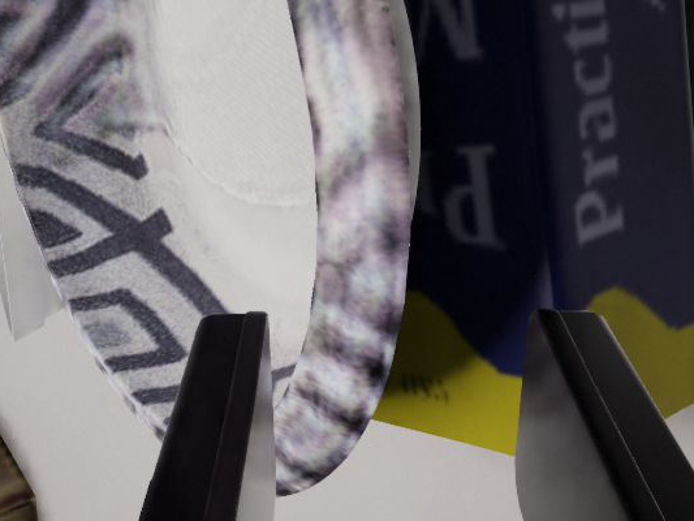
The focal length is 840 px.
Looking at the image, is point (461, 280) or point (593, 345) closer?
point (593, 345)

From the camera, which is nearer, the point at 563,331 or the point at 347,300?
the point at 563,331

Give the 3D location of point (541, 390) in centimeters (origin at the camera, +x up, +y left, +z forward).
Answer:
(-1.1, -1.7, 7.3)

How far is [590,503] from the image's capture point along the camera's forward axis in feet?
0.20

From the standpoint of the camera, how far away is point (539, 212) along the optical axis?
133 mm

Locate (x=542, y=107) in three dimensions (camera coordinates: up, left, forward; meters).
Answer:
(0.023, -0.030, 0.129)

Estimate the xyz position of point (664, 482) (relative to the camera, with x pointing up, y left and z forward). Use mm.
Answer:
(-14, -20, 54)

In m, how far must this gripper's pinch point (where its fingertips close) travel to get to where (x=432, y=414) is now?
0.09

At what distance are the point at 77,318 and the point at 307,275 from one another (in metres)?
0.06

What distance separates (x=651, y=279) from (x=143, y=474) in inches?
13.71

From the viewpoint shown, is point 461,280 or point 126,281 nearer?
point 461,280

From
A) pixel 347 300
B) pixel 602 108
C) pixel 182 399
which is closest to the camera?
pixel 182 399

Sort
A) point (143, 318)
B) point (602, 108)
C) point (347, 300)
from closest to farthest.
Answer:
point (347, 300) < point (602, 108) < point (143, 318)

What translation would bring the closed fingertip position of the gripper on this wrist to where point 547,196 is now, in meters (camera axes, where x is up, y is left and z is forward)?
(0.024, -0.026, 0.050)

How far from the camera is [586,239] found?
0.452ft

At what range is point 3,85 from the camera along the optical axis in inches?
8.00

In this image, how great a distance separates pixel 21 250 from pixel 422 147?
17.3cm

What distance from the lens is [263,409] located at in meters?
0.07

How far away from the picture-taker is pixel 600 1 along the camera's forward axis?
5.32 inches

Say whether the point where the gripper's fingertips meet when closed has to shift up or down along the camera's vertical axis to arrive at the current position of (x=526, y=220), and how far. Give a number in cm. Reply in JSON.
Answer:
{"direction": "up", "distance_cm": 2.0}

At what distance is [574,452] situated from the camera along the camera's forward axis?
0.06m

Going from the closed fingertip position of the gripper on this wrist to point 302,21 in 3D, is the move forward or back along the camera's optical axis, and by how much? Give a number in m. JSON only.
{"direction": "forward", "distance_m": 0.020}

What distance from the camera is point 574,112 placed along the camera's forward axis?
0.13 metres

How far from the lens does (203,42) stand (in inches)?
7.33

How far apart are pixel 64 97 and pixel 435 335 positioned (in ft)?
0.38

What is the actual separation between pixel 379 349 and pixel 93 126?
13.0cm

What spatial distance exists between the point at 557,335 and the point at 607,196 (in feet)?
0.25
